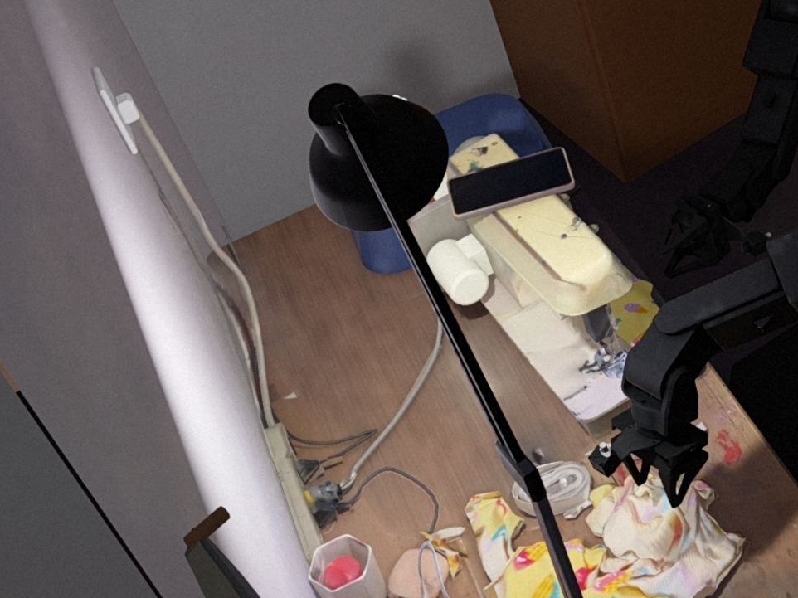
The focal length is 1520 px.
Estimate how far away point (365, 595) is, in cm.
193.2
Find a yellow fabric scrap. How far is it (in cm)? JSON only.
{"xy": [487, 519], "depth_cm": 199.7}
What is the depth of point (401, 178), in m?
1.40
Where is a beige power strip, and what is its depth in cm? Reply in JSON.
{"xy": [278, 439], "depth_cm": 219.8}
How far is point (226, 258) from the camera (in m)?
2.33
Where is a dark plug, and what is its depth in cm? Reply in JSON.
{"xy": [307, 475], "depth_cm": 216.8}
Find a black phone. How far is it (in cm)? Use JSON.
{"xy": [536, 176], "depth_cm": 207.6}
